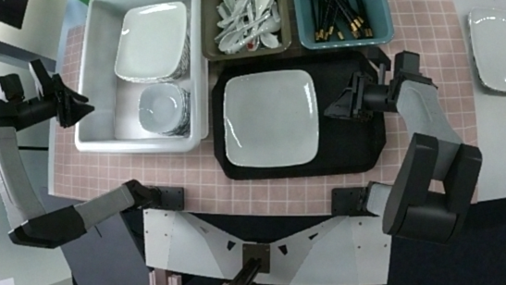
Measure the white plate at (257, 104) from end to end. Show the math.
Actual size ~ 24.0 cm
Edges: (271, 71), (271, 166)
Size in the image = 166 - 71 = 95 px
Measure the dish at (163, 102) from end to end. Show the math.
Actual size ~ 12.7 cm
Edges: (160, 83), (160, 133)
Size in the image = 133 - 83 = 50 px
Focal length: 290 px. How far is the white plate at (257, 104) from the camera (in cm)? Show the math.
Depth = focal length * actual size / size in the image = 290 * 24.0 / 95 = 73.3 cm
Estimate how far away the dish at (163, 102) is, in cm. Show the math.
Depth = focal length * actual size / size in the image = 290 * 12.7 / 50 = 73.7 cm
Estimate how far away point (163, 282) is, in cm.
80.3
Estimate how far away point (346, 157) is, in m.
0.656
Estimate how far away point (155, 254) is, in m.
0.817
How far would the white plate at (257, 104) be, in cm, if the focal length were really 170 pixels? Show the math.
Depth = focal length * actual size / size in the image = 170 * 24.0 / 95 = 42.9 cm
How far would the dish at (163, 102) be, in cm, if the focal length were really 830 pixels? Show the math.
Depth = focal length * actual size / size in the image = 830 * 12.7 / 50 = 210.8 cm
